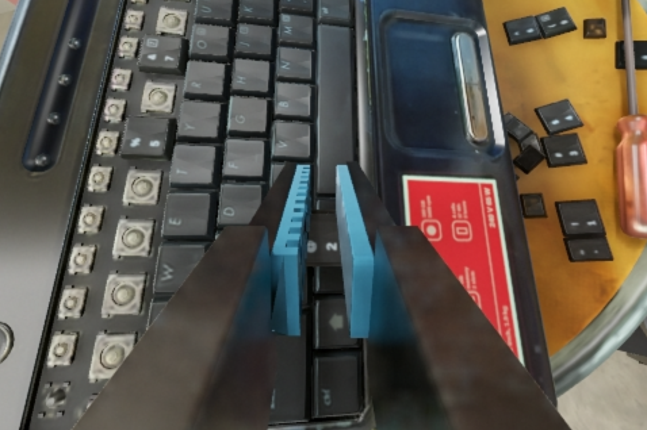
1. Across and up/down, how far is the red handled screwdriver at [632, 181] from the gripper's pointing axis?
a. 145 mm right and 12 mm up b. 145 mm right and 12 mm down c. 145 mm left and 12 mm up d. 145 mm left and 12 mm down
b
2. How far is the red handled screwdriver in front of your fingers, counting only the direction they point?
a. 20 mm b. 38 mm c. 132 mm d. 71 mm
b
